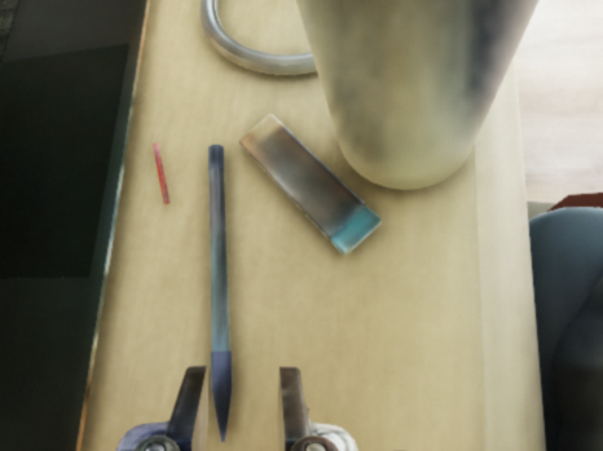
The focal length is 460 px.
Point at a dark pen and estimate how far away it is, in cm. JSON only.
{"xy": [218, 208], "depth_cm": 24.8}
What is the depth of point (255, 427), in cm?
21.1
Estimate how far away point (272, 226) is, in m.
0.247
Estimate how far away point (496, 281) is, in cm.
21.2
